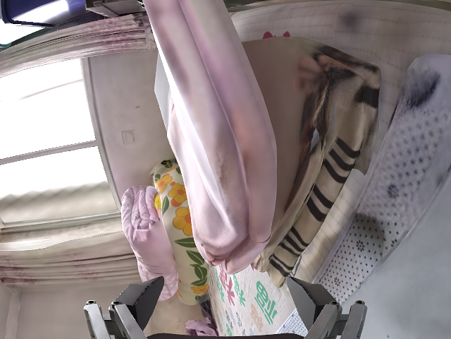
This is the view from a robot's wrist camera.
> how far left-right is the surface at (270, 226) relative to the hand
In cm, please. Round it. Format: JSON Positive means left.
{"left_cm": -4}
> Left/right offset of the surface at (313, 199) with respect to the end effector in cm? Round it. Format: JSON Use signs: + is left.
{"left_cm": -9}
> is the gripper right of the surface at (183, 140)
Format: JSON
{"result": true}
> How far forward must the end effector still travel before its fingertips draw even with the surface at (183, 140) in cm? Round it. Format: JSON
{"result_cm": 17}
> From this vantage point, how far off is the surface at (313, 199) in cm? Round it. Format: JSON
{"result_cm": 22}
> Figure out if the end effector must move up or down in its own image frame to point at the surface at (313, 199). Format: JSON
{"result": "up"}
